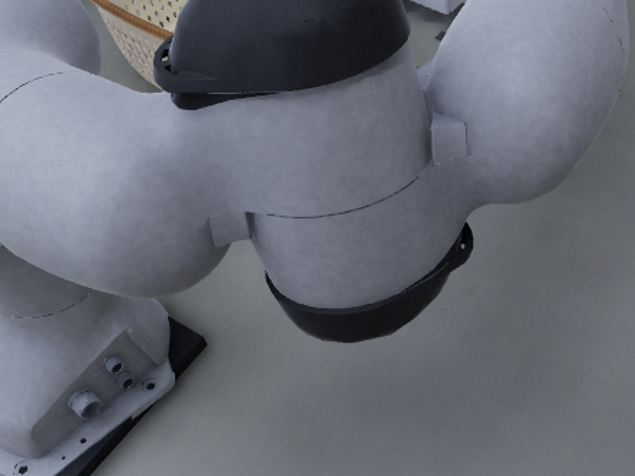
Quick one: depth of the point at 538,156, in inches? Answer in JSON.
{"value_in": 15.9}
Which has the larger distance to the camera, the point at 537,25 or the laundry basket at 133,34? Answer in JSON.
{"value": "laundry basket at 133,34"}
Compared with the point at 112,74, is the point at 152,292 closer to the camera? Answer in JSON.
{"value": true}
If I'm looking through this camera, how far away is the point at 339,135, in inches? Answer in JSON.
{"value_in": 14.8}
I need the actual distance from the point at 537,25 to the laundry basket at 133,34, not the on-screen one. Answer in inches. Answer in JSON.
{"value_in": 27.4}
